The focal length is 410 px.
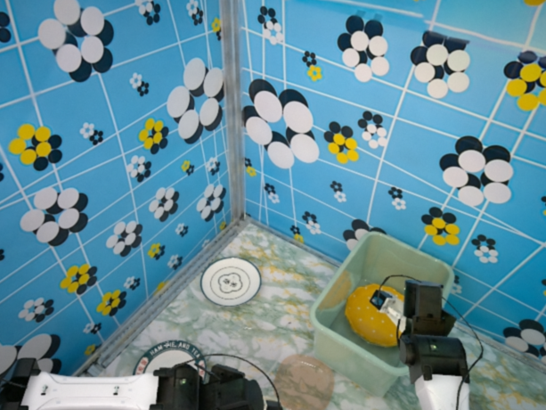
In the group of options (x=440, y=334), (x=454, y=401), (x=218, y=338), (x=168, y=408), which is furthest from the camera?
(x=218, y=338)

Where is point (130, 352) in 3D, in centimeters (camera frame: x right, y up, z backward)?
(-37.1, -38.6, -107.3)

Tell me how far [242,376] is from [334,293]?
0.37 metres

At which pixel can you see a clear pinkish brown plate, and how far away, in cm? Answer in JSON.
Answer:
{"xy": [297, 381], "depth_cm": 102.5}

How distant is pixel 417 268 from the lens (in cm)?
112.0

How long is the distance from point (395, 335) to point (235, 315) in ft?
1.45

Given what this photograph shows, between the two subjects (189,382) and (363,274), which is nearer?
(189,382)

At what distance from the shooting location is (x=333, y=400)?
1.00 metres

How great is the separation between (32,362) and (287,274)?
2.538ft

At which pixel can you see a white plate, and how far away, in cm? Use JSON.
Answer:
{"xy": [219, 282], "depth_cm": 123.4}

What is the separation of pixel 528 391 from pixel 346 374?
45.9 cm

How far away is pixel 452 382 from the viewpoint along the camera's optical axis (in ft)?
1.85

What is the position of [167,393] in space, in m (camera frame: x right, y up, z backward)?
(-0.158, -0.283, -0.615)

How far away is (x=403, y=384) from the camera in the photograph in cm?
102.9

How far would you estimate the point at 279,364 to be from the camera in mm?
1058

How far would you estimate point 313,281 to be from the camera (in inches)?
49.34

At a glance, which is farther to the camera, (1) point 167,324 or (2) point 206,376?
(1) point 167,324

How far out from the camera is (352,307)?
1.17m

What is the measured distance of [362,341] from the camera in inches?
43.67
